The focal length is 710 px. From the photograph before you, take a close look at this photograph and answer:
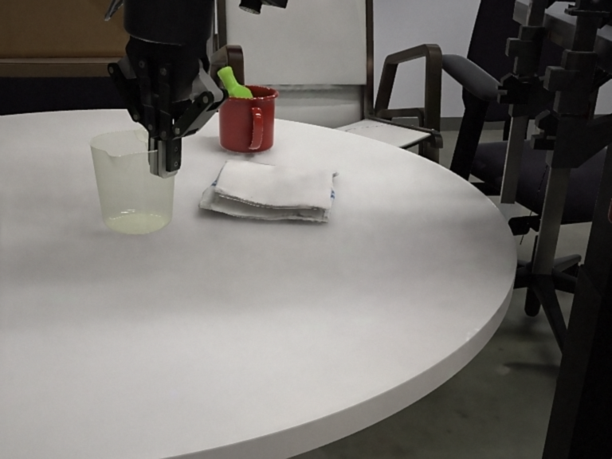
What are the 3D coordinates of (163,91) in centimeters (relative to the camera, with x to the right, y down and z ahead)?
(-12.3, -11.9, 61.5)

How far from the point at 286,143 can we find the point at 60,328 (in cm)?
57.9

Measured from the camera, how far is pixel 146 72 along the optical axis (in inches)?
24.28

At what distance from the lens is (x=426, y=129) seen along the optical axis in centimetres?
172.7

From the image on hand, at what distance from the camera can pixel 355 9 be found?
205.1 centimetres

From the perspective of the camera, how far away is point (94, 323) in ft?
1.86

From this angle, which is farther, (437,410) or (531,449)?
(437,410)

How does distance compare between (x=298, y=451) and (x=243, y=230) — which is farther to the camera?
(x=243, y=230)

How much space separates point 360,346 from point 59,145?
0.65 m

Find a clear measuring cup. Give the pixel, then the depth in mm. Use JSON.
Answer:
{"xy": [149, 203], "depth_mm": 665}

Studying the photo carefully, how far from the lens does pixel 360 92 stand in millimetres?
2143

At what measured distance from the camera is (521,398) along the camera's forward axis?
176.4 centimetres

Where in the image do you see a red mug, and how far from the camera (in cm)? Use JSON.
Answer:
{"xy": [255, 135], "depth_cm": 97.1}

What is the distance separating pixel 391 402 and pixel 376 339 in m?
0.07

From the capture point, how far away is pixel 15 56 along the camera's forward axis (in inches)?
61.95

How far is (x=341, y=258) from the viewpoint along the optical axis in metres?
0.70

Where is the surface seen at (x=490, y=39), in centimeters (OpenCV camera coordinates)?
(49.1, -50.6, 189.7)

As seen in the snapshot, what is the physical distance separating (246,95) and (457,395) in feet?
3.47

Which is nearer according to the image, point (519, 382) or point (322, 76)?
point (519, 382)

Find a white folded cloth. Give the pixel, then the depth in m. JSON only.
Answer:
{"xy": [312, 194], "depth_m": 0.811}
